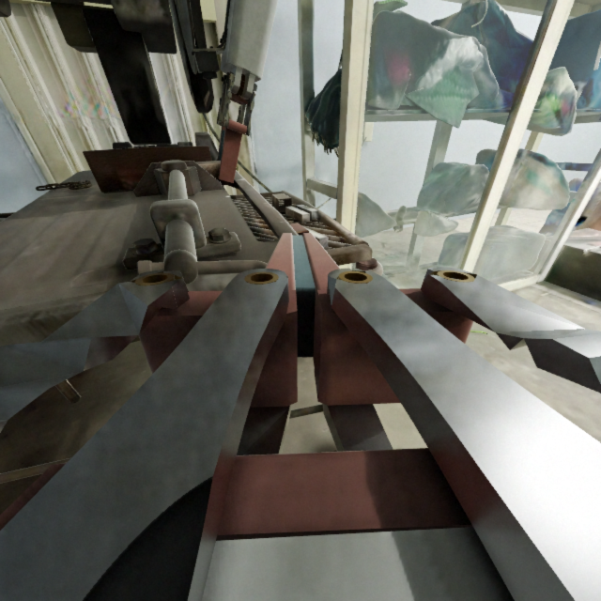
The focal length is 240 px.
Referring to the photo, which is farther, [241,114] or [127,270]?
[241,114]

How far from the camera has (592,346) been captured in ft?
0.083

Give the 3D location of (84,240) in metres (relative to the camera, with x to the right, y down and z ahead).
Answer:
(-0.193, -0.053, 0.216)

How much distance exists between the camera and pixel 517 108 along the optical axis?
71.6cm

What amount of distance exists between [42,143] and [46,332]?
162.0 cm

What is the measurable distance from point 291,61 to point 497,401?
1865 millimetres

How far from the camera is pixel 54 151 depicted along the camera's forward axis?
115.4cm

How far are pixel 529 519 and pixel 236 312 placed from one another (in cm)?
2.9

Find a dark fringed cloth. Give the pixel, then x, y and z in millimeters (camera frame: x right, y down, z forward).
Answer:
[320, 126], at (55, -473, 654)

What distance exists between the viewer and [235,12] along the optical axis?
0.813 ft

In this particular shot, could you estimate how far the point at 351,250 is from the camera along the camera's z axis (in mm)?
292

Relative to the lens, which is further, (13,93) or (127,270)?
(13,93)

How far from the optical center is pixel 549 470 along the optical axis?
0.56 inches

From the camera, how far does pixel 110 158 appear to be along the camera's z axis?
31.3 centimetres

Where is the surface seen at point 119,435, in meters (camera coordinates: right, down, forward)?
(-0.012, 0.009, 0.016)

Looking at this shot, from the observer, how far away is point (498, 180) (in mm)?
821

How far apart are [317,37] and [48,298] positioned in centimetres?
187.1

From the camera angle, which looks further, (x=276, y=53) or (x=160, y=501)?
(x=276, y=53)
